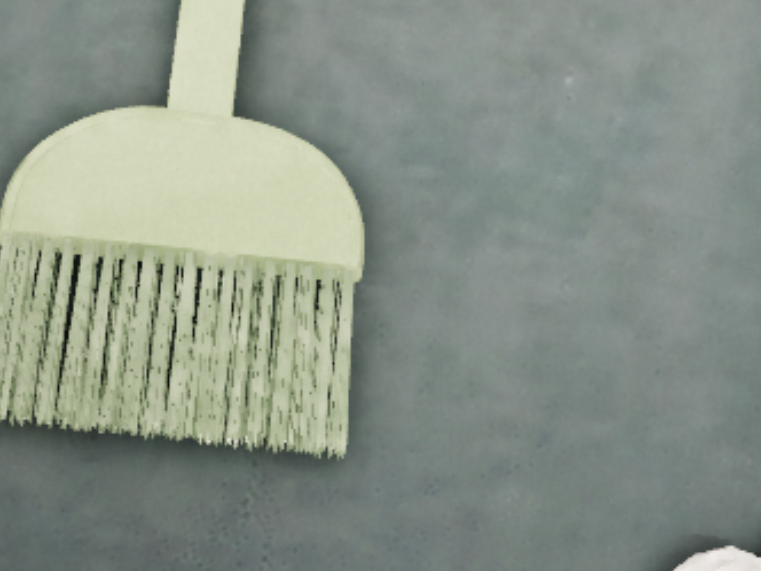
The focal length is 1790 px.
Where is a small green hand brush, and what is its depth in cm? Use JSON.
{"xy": [198, 209], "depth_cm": 60.3}
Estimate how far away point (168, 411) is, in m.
0.581
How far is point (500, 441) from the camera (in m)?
0.605
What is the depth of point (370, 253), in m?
0.622
